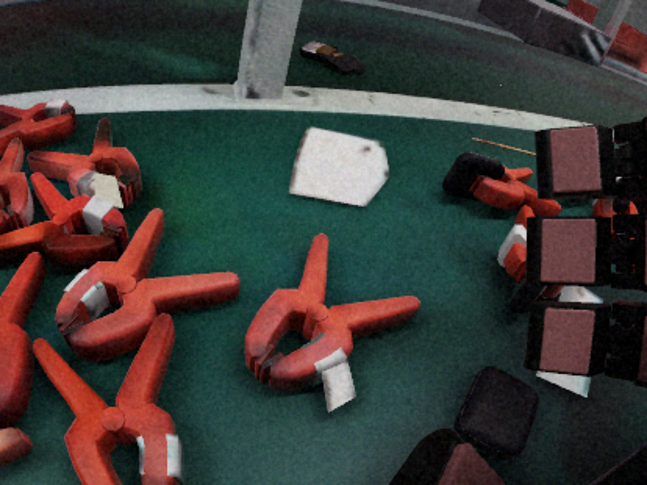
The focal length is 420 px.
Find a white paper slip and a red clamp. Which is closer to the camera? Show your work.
White paper slip: pixel (352, 169), depth: about 27.6 cm
Red clamp: pixel (22, 124), depth: about 19.6 cm
Comparison: 19.6 < 27.6
Closer: red clamp
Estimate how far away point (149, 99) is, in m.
0.278
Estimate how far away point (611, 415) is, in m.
0.187
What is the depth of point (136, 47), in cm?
33.7
